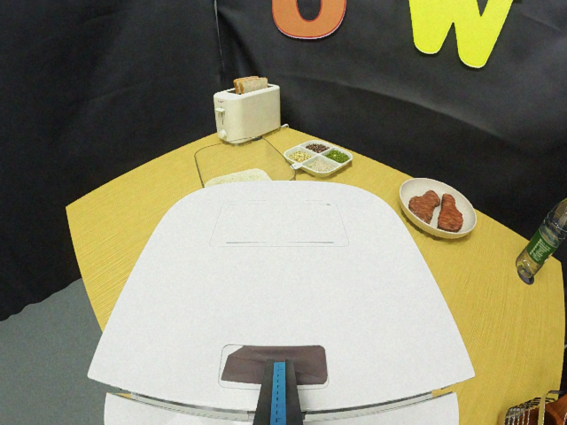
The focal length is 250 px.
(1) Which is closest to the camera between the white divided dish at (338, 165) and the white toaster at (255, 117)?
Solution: white divided dish
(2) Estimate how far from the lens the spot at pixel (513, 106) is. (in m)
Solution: 0.433
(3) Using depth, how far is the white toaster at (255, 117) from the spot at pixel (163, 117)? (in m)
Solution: 0.556
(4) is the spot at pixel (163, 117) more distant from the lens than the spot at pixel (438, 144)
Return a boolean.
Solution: true
